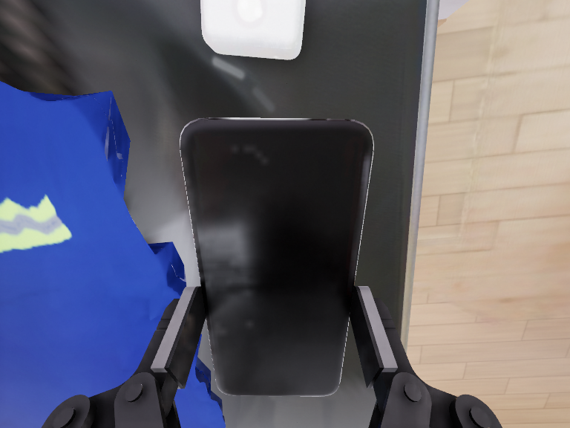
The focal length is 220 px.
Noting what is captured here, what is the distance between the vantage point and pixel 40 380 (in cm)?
30.7

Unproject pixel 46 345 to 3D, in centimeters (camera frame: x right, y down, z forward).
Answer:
(-30.9, 17.1, 28.4)

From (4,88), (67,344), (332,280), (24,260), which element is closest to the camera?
(332,280)

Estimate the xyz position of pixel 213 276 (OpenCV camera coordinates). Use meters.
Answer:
(-0.035, 0.030, 0.107)

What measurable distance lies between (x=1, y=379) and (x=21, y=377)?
0.100 ft

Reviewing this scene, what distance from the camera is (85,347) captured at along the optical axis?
27.8 cm

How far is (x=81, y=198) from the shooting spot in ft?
0.632

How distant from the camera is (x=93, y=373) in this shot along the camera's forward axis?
29.4 cm

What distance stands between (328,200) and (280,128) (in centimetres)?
3.5

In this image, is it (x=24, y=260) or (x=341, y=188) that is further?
(x=24, y=260)

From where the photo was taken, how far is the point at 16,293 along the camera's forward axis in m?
0.255

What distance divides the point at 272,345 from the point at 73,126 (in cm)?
21.9

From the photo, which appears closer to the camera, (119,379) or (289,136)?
(289,136)

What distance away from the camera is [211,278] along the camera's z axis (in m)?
0.108

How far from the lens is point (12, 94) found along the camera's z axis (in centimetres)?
17.2

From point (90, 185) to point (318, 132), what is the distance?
0.680 ft

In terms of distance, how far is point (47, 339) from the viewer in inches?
11.02
